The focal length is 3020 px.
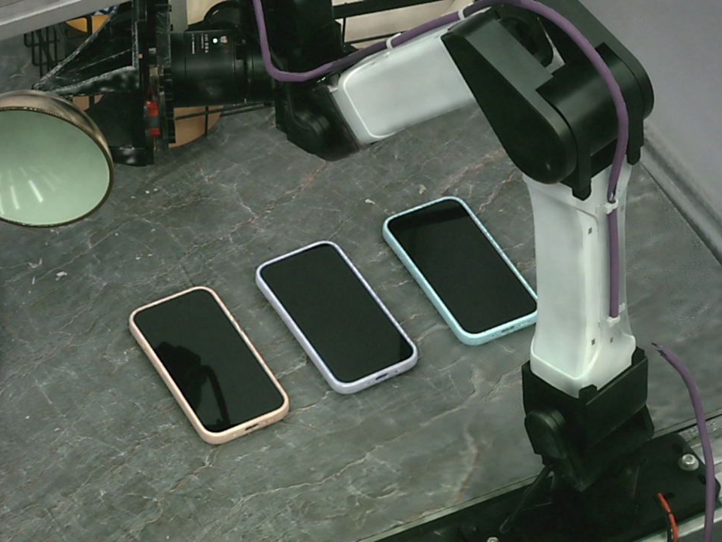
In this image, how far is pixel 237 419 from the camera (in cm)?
234.0

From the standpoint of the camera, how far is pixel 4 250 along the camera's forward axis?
2.48m

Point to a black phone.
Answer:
(321, 279)

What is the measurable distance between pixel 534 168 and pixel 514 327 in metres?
0.41

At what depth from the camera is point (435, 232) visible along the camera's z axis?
2.49 m

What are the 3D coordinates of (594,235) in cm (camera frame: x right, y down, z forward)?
(16.1, -2.5, 208.2)

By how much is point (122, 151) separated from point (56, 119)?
0.06 m

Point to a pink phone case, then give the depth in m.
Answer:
[224,435], 2.330 m

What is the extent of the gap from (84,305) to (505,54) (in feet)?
1.82

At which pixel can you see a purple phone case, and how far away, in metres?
(289, 323), 2.416 metres

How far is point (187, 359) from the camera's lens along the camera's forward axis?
2382 mm

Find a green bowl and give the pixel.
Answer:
[22,181]

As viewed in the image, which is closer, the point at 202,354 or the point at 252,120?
the point at 202,354

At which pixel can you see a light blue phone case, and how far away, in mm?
[430, 293], 2444 mm

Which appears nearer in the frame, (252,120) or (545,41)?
(545,41)

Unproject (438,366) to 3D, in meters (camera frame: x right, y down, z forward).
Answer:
(0.062, 0.076, 2.403)

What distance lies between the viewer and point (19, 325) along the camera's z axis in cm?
241.8

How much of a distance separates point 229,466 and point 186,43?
32.8cm

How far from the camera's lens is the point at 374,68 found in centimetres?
215.7

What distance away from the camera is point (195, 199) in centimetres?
252.5

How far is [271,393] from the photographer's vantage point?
92.87 inches

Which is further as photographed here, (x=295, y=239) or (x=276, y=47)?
(x=295, y=239)
